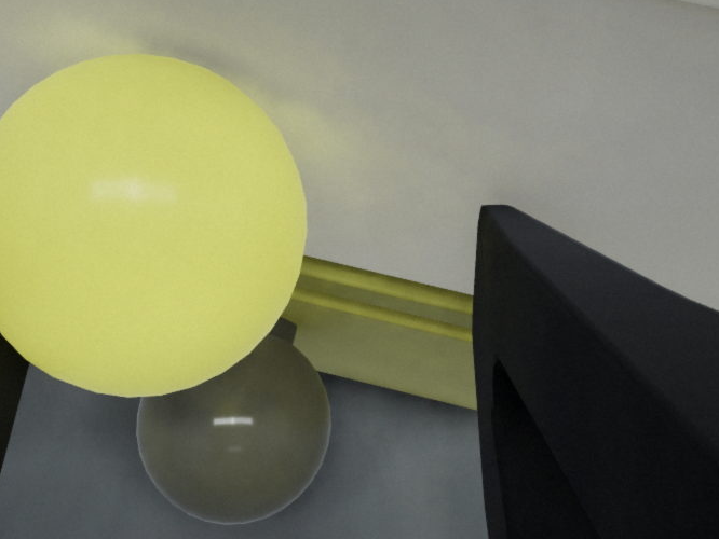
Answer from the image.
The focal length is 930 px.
<question>What two moves in the plane perpendicular to the gripper's axis would put the TCP in line with point <145, 422> (cm)? Return JSON. Count right and up as positive.</question>
<answer>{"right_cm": -1.9, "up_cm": -4.0}</answer>
<question>Point <402, 274> within 5 cm of the fingers' ends? Return JSON.</question>
<answer>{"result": true}</answer>
<question>How much does the wrist need to advance for the fingertips to be even with point <145, 422> (cm)? Return JSON.</question>
<answer>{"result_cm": 2.1}</answer>
